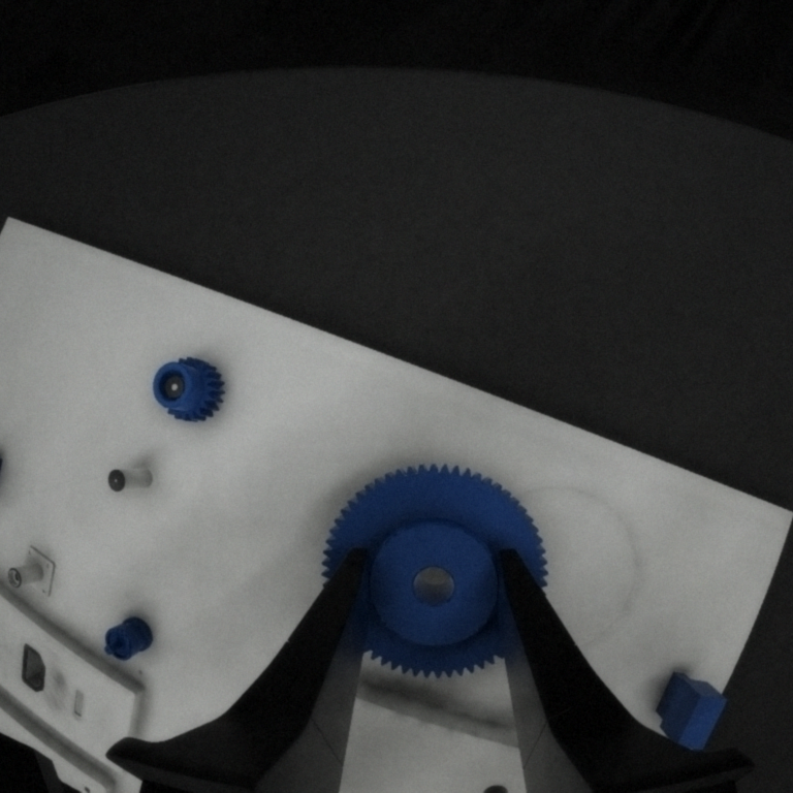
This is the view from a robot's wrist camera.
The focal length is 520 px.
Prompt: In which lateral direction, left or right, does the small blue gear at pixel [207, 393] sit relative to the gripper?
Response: left

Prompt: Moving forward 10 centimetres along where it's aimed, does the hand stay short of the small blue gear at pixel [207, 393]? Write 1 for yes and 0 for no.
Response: 0

